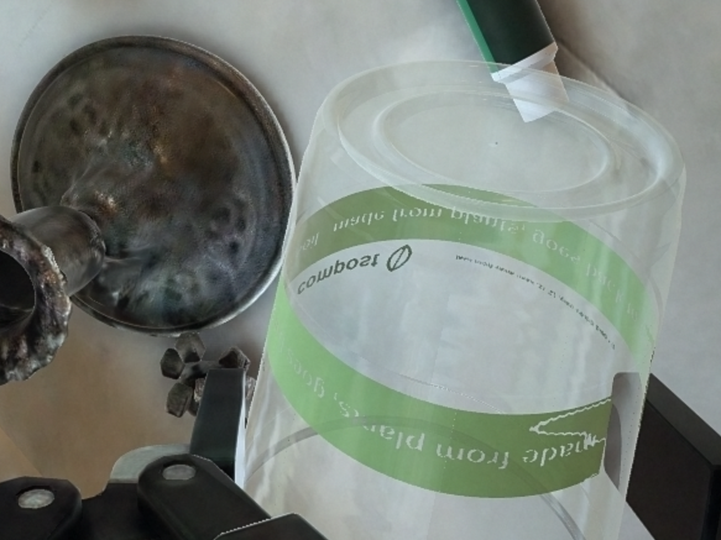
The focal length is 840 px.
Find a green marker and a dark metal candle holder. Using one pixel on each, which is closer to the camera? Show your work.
Green marker: at (497, 33), depth ~ 20.3 cm
Dark metal candle holder: at (132, 132), depth ~ 24.3 cm
Compare the depths: 20.3 < 24.3
Answer: green marker
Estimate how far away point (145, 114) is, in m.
0.242
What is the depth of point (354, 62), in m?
0.232
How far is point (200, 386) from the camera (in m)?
0.253
